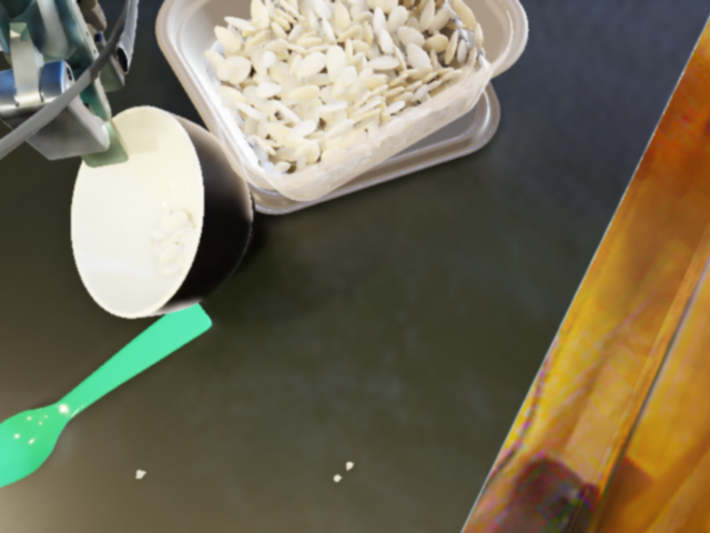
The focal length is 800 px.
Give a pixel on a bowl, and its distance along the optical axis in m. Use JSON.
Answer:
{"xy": [161, 144], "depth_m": 0.458}

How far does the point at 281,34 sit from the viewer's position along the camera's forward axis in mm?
473

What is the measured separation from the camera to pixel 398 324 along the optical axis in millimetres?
466

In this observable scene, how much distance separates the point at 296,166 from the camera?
1.500 ft

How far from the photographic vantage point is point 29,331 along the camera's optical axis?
0.482m

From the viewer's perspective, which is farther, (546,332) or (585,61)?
(585,61)

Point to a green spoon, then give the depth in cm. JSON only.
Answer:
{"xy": [4, 445], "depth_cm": 45.9}

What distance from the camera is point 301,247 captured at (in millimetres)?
484

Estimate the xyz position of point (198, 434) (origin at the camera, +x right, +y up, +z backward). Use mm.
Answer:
(-89, -95, -456)

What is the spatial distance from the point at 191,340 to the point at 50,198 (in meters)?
0.132

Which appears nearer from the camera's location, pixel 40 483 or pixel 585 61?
pixel 40 483

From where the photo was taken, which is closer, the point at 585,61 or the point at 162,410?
the point at 162,410

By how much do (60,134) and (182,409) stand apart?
7.26 inches

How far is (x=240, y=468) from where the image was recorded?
449 mm

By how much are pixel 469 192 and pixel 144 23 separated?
0.805 ft

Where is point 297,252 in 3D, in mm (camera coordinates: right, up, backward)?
(-34, 8, -483)

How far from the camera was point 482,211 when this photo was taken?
482 millimetres

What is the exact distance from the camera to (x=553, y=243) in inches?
18.60

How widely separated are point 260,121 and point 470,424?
212mm
